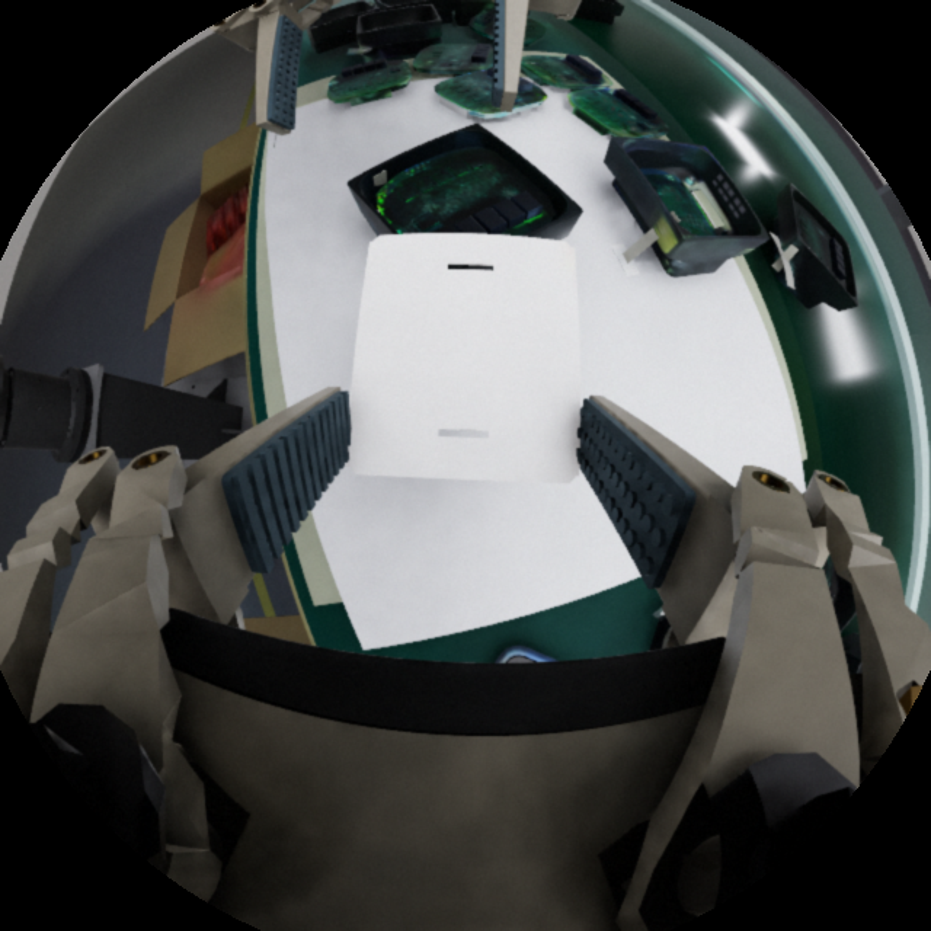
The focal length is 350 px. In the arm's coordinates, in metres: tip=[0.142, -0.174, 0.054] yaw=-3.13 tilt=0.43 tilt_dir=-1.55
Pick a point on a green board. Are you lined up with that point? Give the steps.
Green board: at (623, 112)
Where the gripper would land: (466, 438)
Offset right in the image ≈ 0.129 m
Offset up in the image ≈ 0.304 m
Image right, in the arm's axes = (cos(yaw), sin(yaw)) = (cos(-3.13), sin(-3.13)) = (-1.000, -0.012)
Image up, in the arm's axes = (-sin(yaw), cos(yaw)) = (0.012, -1.000)
Move = offset right × image right + offset up × image up = 0.129 × (-1.000, -0.012) + 0.304 × (0.012, -1.000) = (-0.125, -0.306) m
Target = tip + move = (0.142, -0.174) + (-0.125, -0.306) = (0.017, -0.480) m
Length of the move = √((-0.125)² + (-0.306)²) = 0.331 m
Lined up (within 0.02 m)? 0.331 ≥ 0.02, so no
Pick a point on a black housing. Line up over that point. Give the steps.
Black housing: at (645, 185)
Where the gripper would land: (466, 438)
Offset right in the image ≈ 0.099 m
Offset up in the image ≈ 0.153 m
Image right, in the arm's axes = (cos(yaw), sin(yaw)) = (cos(-3.13), sin(-3.13)) = (-1.000, -0.012)
Image up, in the arm's axes = (-sin(yaw), cos(yaw)) = (0.012, -1.000)
Move = offset right × image right + offset up × image up = 0.099 × (-1.000, -0.012) + 0.153 × (0.012, -1.000) = (-0.097, -0.154) m
Target = tip + move = (0.142, -0.174) + (-0.097, -0.154) = (0.045, -0.328) m
Length of the move = √((-0.097)² + (-0.154)²) = 0.182 m
Already lined up (within 0.02 m)? 0.182 ≥ 0.02, so no
